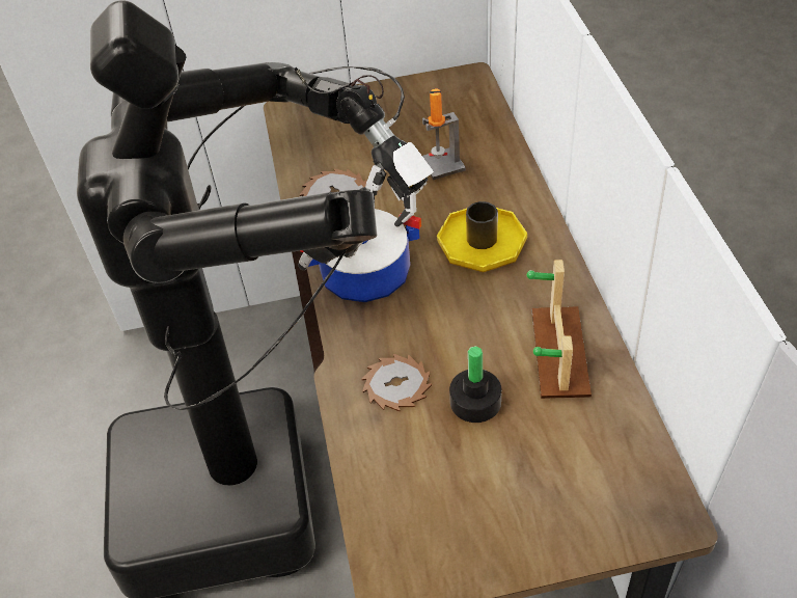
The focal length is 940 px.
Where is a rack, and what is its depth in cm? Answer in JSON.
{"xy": [565, 361], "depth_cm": 164.0}
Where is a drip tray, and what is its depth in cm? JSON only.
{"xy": [501, 241], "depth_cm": 197.5}
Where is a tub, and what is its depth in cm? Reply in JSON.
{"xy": [339, 280], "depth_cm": 185.9}
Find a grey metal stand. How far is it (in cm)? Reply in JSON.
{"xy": [448, 161], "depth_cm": 215.1}
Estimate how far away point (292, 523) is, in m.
2.18
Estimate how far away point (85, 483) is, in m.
2.54
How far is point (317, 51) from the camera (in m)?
2.30
